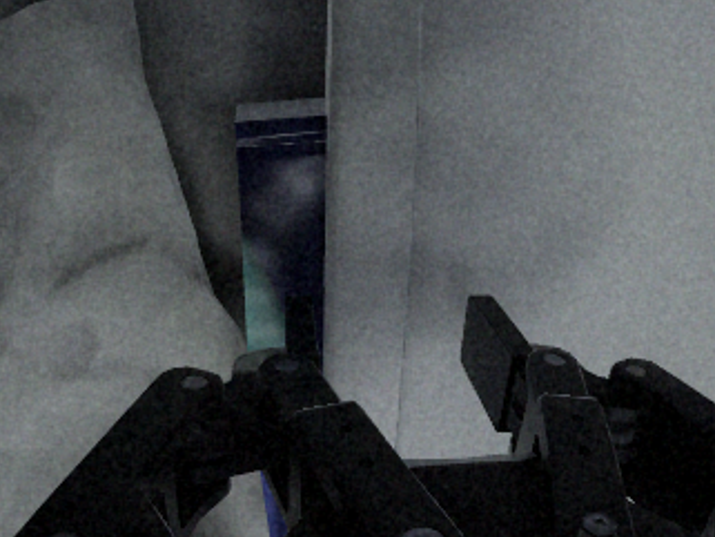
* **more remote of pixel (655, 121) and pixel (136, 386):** Pixel (136, 386).
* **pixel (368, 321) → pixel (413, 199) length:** 0.04 m.
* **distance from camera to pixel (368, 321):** 0.19 m.
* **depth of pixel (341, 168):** 0.17 m.
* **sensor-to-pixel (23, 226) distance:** 0.20 m.
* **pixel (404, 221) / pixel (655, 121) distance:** 0.09 m.
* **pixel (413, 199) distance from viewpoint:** 0.18 m.
